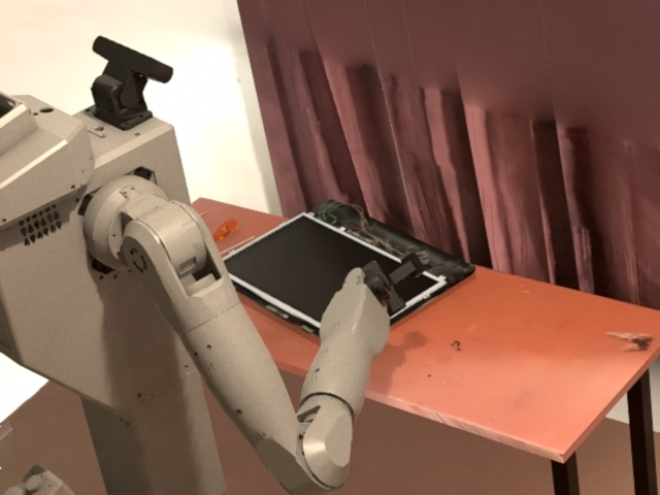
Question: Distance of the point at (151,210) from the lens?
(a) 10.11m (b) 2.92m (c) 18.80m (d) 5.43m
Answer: b

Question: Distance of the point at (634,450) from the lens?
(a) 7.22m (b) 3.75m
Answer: b

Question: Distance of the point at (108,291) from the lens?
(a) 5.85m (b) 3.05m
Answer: b

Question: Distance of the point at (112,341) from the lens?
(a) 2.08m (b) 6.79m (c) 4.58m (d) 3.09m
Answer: d

